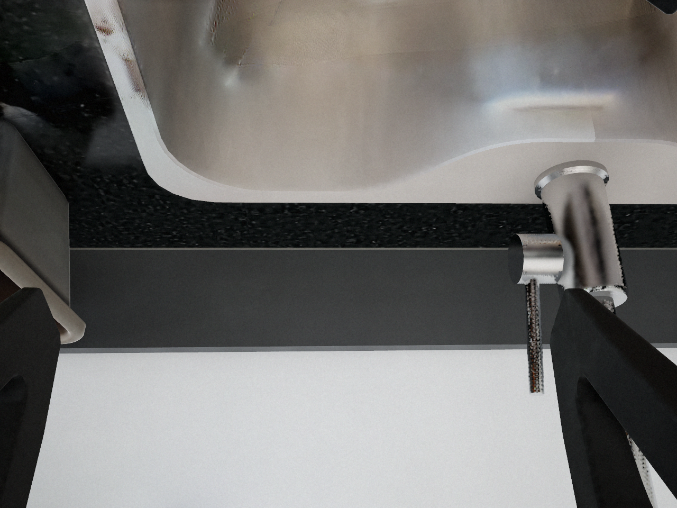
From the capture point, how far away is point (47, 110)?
434mm

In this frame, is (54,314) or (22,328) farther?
(54,314)

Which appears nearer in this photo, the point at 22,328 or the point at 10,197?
the point at 22,328

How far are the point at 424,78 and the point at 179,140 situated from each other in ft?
0.633

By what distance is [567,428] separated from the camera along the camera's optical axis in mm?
116

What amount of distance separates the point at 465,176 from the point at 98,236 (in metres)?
0.312

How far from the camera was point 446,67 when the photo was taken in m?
0.522

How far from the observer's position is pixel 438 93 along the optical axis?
0.519 meters

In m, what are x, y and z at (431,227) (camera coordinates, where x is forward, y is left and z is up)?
(0.590, -0.080, 0.022)

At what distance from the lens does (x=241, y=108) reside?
0.549 meters

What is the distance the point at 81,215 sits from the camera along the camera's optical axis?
1.819 ft

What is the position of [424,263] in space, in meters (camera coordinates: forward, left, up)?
(0.619, -0.077, -0.008)

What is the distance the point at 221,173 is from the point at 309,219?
0.090m

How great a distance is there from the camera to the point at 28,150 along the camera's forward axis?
0.460 meters

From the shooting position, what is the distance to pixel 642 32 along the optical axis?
519 mm

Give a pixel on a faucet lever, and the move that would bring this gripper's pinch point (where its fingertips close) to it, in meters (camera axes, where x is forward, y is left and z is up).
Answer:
(523, 253), offset (0.351, -0.134, 0.011)

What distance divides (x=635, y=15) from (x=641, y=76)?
6.0cm

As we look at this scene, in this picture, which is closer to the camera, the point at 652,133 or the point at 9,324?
the point at 9,324
